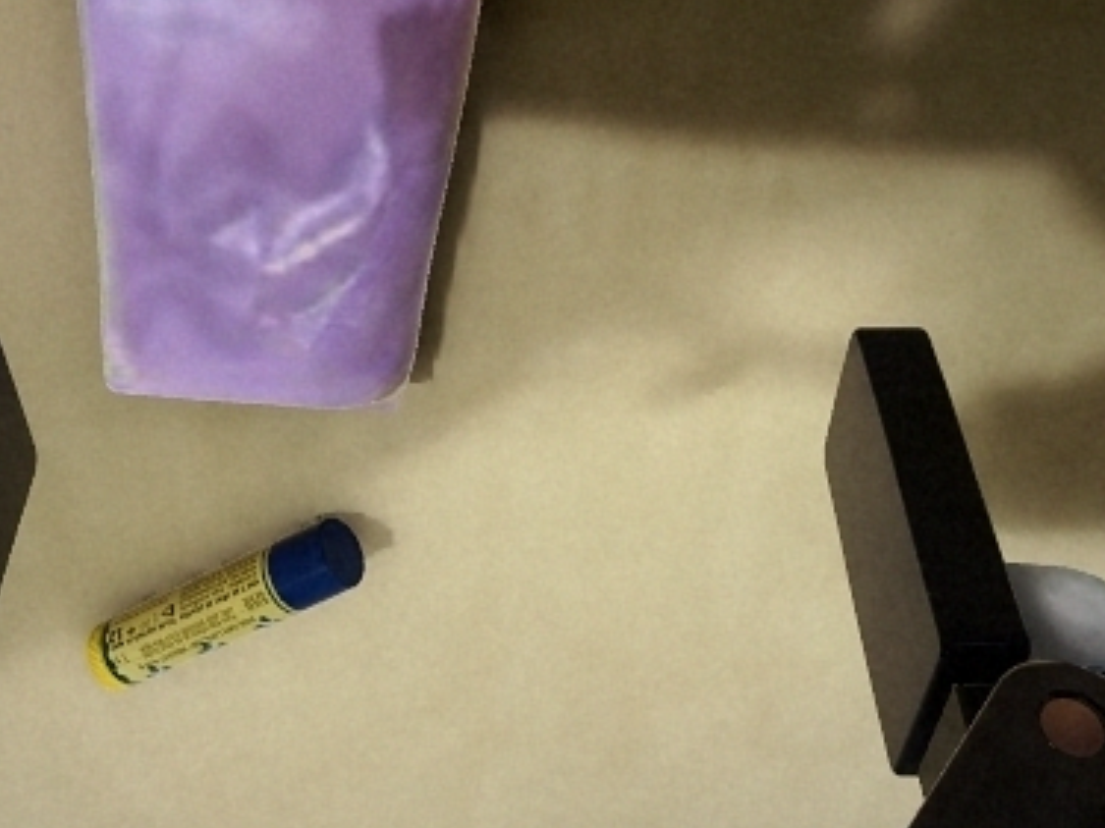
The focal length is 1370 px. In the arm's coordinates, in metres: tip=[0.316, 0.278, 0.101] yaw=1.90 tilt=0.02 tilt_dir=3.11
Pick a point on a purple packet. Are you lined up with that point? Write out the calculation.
Purple packet: at (278, 190)
Where the gripper would land: (438, 26)
Gap right in the picture ≈ -0.025 m
Gap up in the picture ≈ -0.026 m
Picture right, in the arm's axes = (cos(yaw), sin(yaw)) = (cos(1.90), sin(1.90)) = (-0.323, 0.946)
Picture up, in the arm's axes = (-sin(yaw), cos(yaw)) = (-0.946, -0.323)
Move = gap right × picture right + gap up × picture up = -0.025 × (-0.323, 0.946) + (-0.026) × (-0.946, -0.323) = (0.033, -0.015) m
New position = tip + move = (0.316, 0.278) + (0.033, -0.015) = (0.349, 0.263) m
Distance to move = √(0.033² + (-0.015)²) = 0.036 m
Lined up (within 0.02 m)? 0.036 ≥ 0.02, so no
